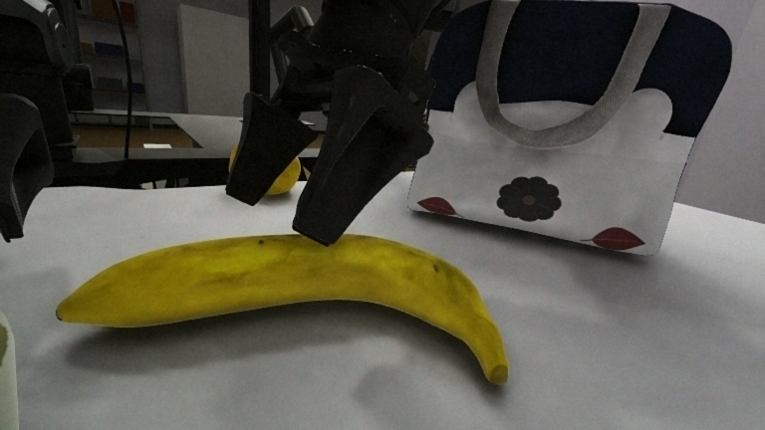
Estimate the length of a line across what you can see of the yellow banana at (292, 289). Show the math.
True size ≈ 17.2 cm
Edges: (114, 264), (491, 318)
Size in pixels = √((491 − 114)² + (318 − 264)²) = 381 px
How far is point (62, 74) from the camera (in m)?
0.439
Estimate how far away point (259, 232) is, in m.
0.277
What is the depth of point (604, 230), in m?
0.309
